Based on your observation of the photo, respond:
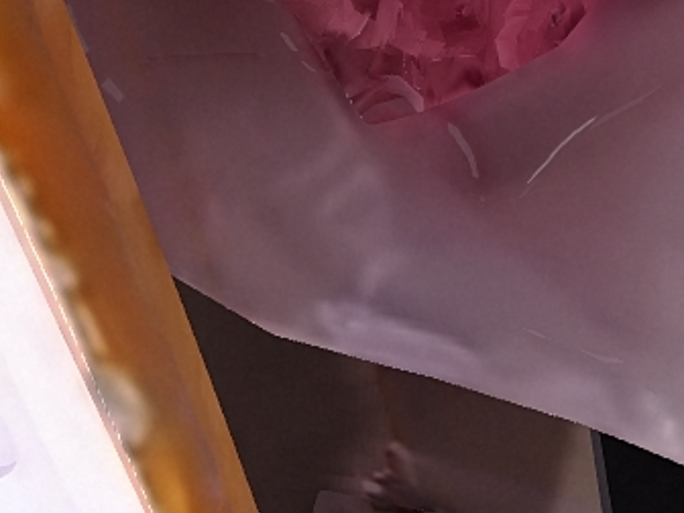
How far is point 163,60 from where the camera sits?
0.37 metres

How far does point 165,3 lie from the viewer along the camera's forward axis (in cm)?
36.7

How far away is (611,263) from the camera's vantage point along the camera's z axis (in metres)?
0.37

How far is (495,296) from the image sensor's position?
35.7 centimetres

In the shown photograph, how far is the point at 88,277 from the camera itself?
0.509 feet

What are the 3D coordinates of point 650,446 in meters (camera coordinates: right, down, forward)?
(0.102, 0.064, 0.353)

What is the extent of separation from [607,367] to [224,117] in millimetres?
163

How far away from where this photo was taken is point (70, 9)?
352 mm

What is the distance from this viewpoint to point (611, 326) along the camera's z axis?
354mm

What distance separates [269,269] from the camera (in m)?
0.36

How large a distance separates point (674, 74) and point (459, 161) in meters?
0.08

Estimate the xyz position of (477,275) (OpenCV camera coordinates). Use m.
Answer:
(0.047, 0.007, 0.367)

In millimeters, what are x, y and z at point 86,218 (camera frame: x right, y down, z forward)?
(-41, -6, 154)

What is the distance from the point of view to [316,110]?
0.39 metres
